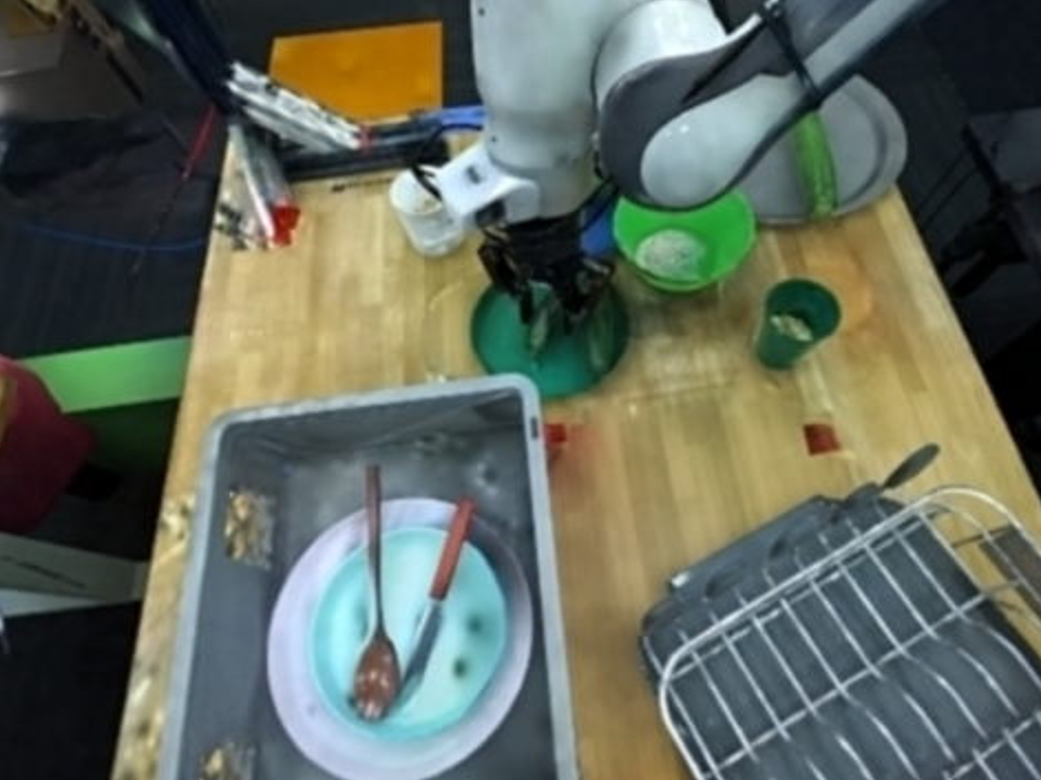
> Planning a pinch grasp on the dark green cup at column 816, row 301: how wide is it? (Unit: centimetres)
Approx. 9.8 cm.
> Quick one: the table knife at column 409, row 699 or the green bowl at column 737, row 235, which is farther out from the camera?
The green bowl.
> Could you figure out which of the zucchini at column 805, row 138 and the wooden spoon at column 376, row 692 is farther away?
The zucchini.
